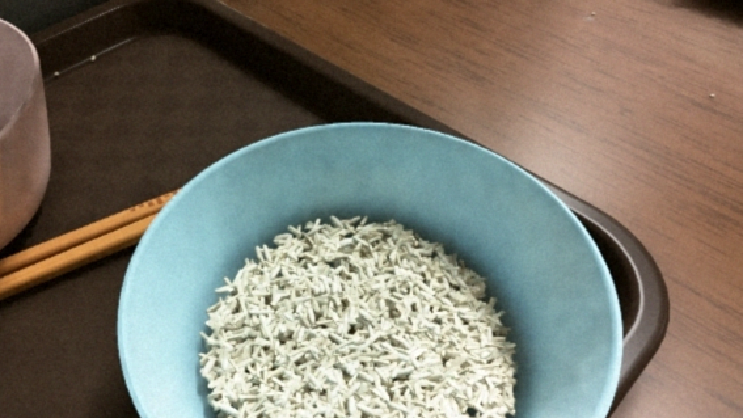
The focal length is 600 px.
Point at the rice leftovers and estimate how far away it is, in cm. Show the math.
Location: (311, 388)
Edges: (205, 343), (516, 343)
Apparent size = 516 − 205 = 311 px
Physical size ≈ 9.0 cm
Depth = focal length × physical size ÷ apparent size = 600 × 9.0 ÷ 311 = 17.4 cm
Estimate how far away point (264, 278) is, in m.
0.185
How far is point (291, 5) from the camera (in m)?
0.343
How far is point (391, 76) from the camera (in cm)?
29.7
